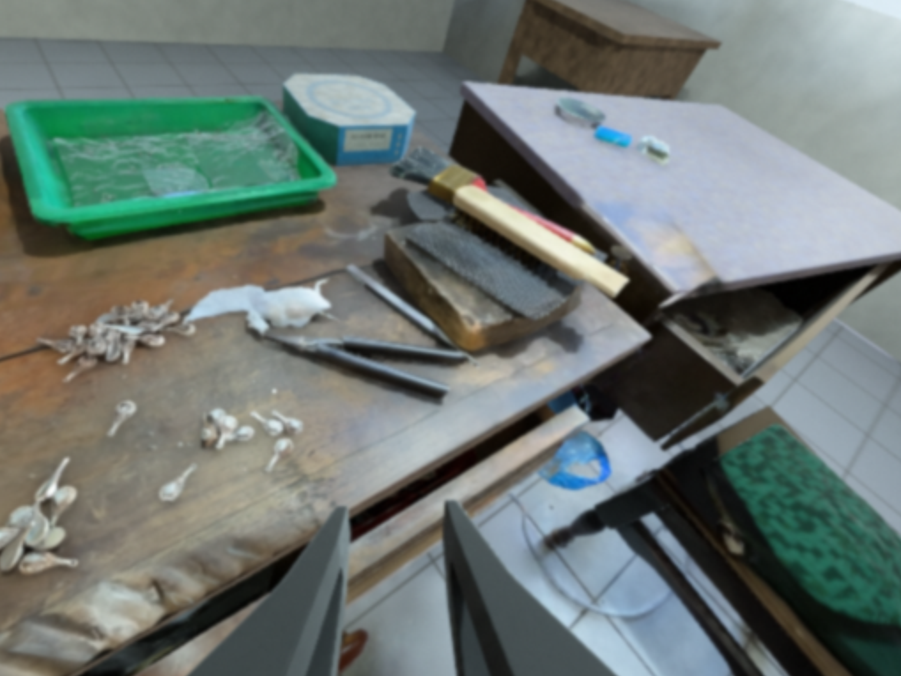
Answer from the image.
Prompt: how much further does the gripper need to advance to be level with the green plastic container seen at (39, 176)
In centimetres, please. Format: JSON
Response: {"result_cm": 25.2}

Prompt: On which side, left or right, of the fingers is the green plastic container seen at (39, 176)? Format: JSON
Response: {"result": "left"}

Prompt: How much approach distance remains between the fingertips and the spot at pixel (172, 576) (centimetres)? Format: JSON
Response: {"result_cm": 4.8}

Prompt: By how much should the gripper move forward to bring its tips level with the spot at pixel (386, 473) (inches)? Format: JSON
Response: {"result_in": 4.3}

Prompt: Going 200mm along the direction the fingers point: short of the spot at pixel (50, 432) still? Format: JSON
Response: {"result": false}

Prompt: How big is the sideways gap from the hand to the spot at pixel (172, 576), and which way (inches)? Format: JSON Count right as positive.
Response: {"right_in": -4.3}

